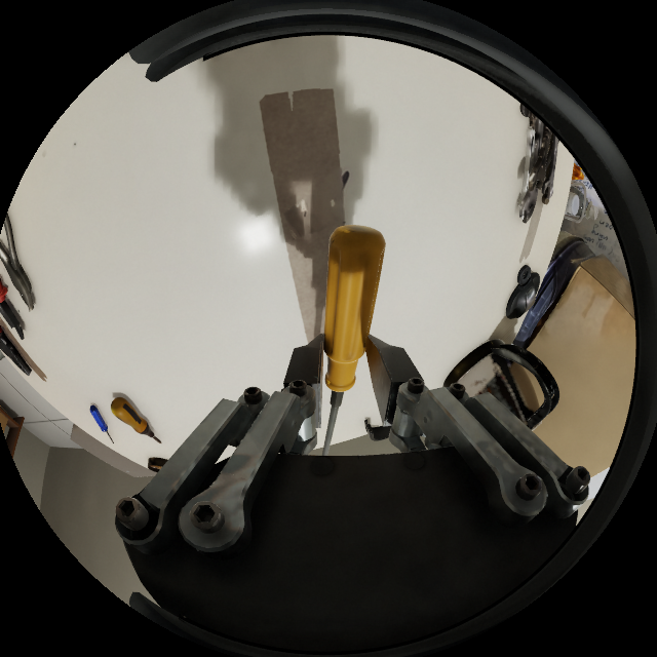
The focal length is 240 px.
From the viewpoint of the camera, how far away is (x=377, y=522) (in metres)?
0.030

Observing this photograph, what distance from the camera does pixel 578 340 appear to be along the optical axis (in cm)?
22.5

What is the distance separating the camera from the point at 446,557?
0.021m

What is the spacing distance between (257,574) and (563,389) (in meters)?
0.488

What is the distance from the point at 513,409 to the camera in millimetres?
256

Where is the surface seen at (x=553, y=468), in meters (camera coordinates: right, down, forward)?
(0.044, 0.028, 0.025)

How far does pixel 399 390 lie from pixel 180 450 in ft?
0.198

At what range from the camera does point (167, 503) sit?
0.079 feet

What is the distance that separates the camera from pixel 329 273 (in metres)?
0.099

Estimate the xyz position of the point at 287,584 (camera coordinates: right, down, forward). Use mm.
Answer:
(-6, 36, 19)

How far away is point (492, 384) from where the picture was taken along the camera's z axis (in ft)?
0.946

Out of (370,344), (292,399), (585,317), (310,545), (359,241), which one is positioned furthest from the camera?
(585,317)

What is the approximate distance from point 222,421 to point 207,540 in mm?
27

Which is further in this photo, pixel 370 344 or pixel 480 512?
pixel 370 344

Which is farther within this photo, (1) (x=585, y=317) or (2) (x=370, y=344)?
(1) (x=585, y=317)

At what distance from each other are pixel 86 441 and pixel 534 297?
94.0cm

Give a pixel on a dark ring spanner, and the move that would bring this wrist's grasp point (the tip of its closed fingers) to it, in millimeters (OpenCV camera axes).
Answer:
(537, 168), offset (189, -156, -12)

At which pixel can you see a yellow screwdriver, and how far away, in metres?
(354, 273), 0.091 metres

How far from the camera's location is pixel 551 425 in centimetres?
27.2
